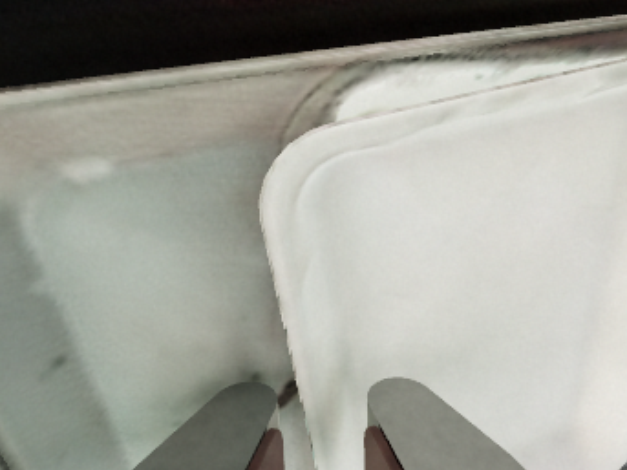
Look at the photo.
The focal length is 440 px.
Q: distance between the point at (370,59) and the point at (31,284)?
(a) 16.3cm
(b) 10.2cm
b
So how far away from us is the point at (31,284) in this picture?
(a) 11.7cm
(b) 4.7cm
(c) 7.4cm
(d) 18.3cm
a
distance camera the point at (145,88)
(a) 8.5cm
(b) 14.4cm
a
